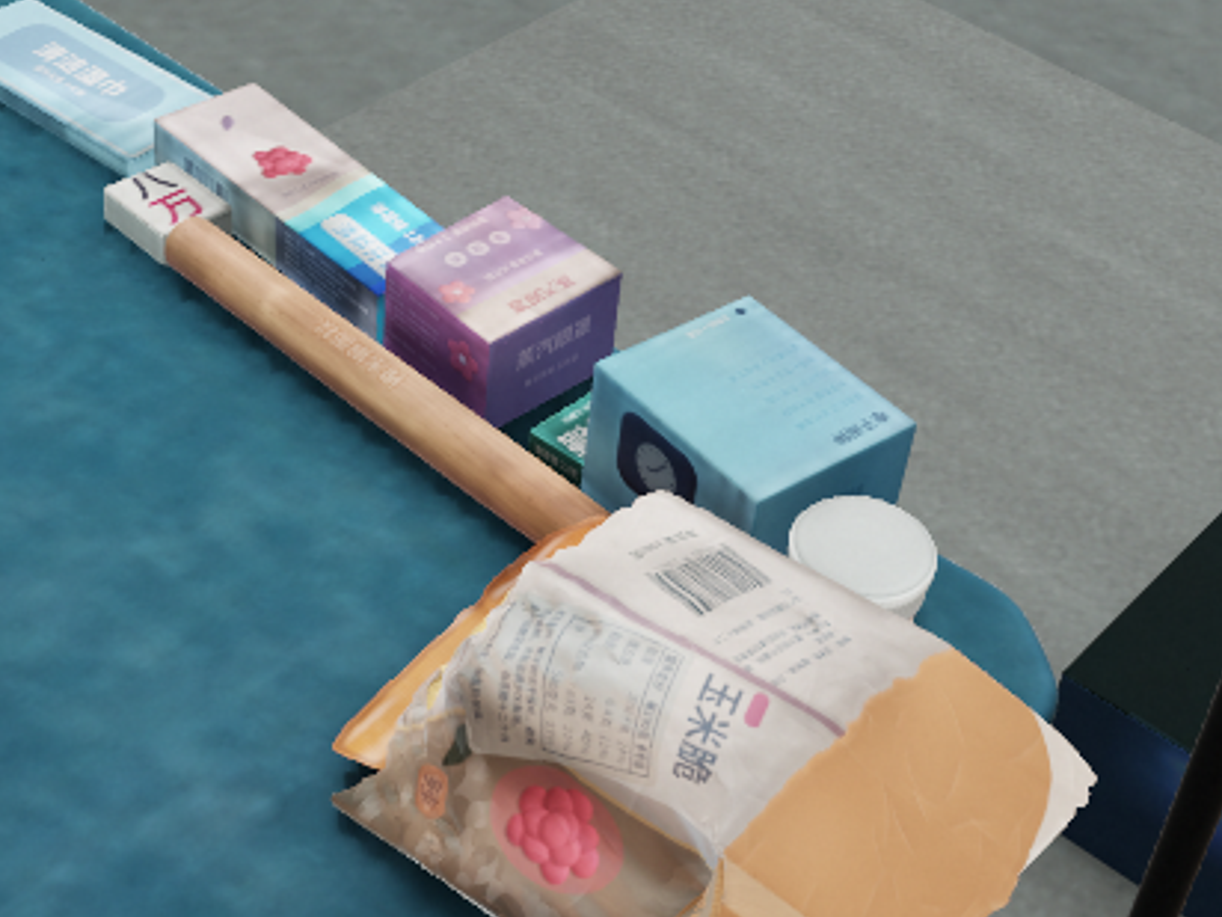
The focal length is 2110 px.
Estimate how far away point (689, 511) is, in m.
0.689
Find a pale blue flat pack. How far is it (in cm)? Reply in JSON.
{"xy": [37, 75], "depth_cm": 97.1}
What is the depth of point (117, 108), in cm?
95.5
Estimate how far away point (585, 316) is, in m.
0.824
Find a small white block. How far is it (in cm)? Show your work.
Pixel: (158, 188)
Opposite edges: (122, 231), (211, 193)
Size in the image = sqrt((211 - 122)^2 + (231 - 193)^2) = 97 px
Actual size: about 4.1 cm
Distance from the camera = focal length * actual size / size in the image = 2110 * 4.1 / 97 = 89.2 cm
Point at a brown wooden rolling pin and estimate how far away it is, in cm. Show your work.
Pixel: (428, 422)
Opposite edges: (362, 412), (400, 359)
Size in the image = sqrt((400 - 362)^2 + (412 - 359)^2) = 65 px
Actual size: about 2.5 cm
Distance from the camera = focal length * actual size / size in the image = 2110 * 2.5 / 65 = 81.2 cm
